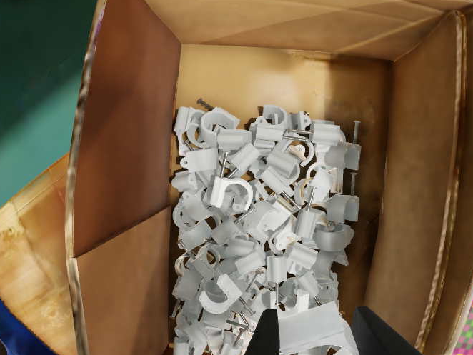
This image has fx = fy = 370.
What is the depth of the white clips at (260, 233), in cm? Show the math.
Real size ~ 11.2 cm
Edges: (179, 230), (352, 237)
Size in the image = sqrt((352 - 179)**2 + (237 - 230)**2) = 173 px
Depth = focal length * real size / size in the image = 370 * 11.2 / 173 = 24.0 cm
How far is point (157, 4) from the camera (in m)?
0.157
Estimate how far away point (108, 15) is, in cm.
12.1
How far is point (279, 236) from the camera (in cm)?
22.7
